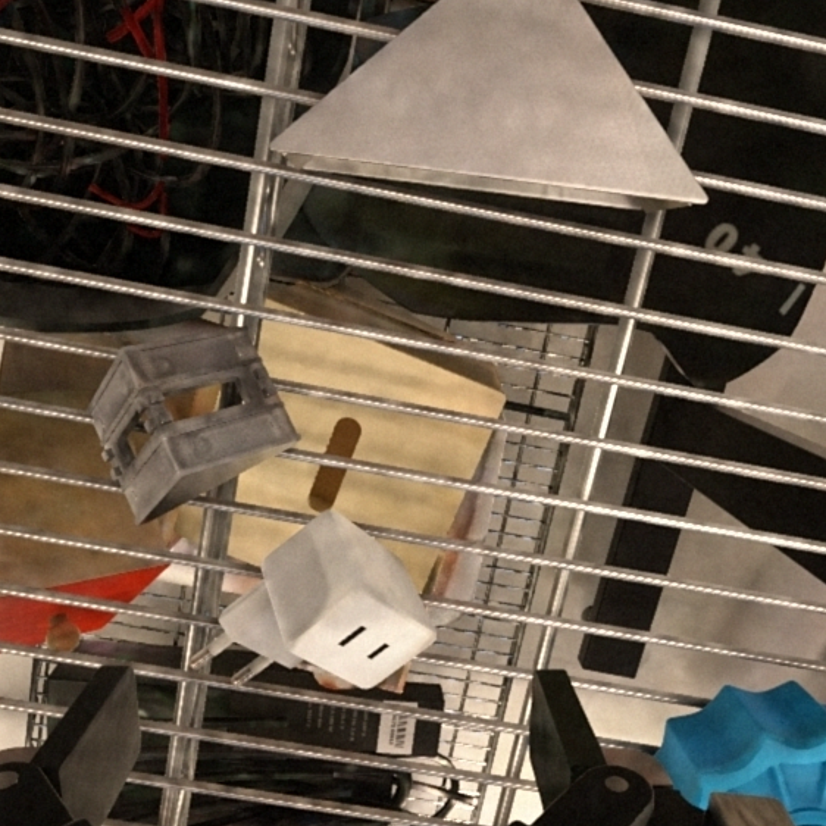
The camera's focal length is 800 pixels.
how to center the jaws on the white power adapter? left or right, up or down, how much
Answer in cm. Number only. Count right and down as positive.

[-1.1, -0.9]

my fingertips and the spot at (x=590, y=69): how far apart, in cm? Number only.

15.4

Does the hand's line of travel pass the small grey bracket at a distance of 5 cm or less? Return a boolean.

false

In the image, to point at the grey triangular block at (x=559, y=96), up or down for the end effector?

up

how far r the fingers from the spot at (x=396, y=279)
Answer in cm. Number only.

40.5

What three-part shift, in the hand's frame, reaches the spot at (x=376, y=74), in cm? Number only. Use signs: + is right and down and forward.

[1.0, -13.8, 2.5]

Checking: how far is the small grey bracket from my camera right now, in cm? Number only.

20.7

